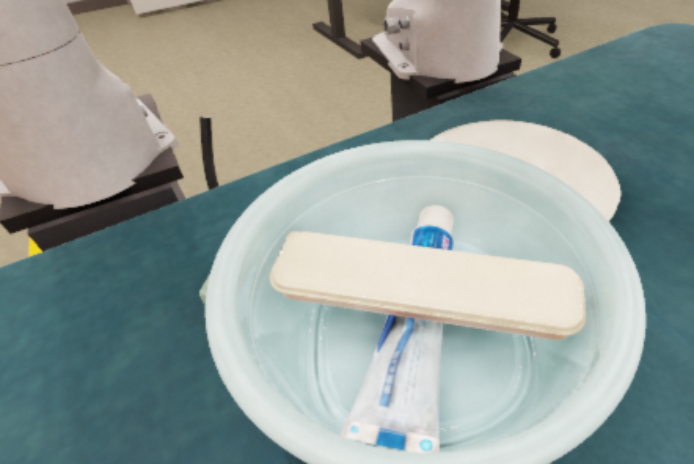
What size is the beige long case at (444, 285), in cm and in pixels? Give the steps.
True span ≈ 20.1 cm
Opposite edges: (274, 261), (585, 306)
Span in the image = √((585 − 274)² + (306 − 261)²) = 314 px
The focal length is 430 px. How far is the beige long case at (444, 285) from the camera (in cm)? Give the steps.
Distance = focal length × true span ÷ span in the image = 430 × 20.1 ÷ 314 = 27.5 cm
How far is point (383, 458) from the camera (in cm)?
18.8
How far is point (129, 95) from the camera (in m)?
0.458
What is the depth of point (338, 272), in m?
0.286
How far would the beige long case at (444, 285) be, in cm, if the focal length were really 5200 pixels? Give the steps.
Distance = focal length × true span ÷ span in the image = 5200 × 20.1 ÷ 314 = 332.9 cm
